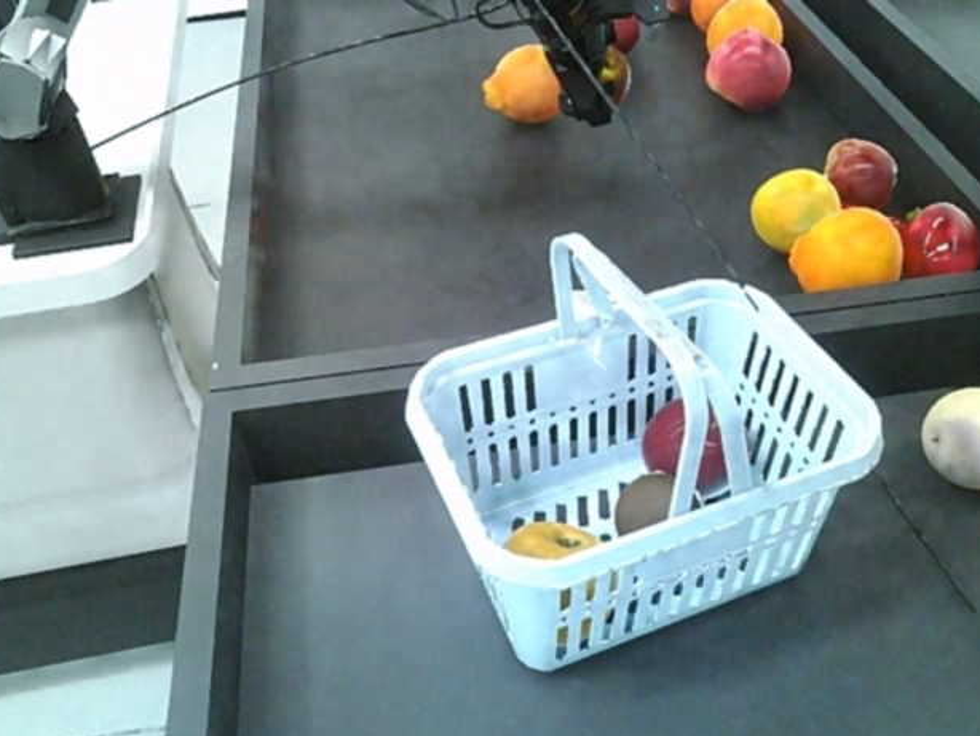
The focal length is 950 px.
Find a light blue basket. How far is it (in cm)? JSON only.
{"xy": [709, 369], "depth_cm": 50.3}
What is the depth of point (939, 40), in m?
1.315
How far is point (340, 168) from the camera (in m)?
1.134
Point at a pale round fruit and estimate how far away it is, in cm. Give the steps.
Pixel: (971, 430)
Endpoints: (978, 388), (978, 488)
Apparent span = 488 - 388 = 100 px
Physical span ≈ 7.6 cm
Distance from the camera = focal length · physical span / apparent span = 950 · 7.6 / 100 = 72.2 cm
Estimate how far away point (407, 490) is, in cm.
77.0
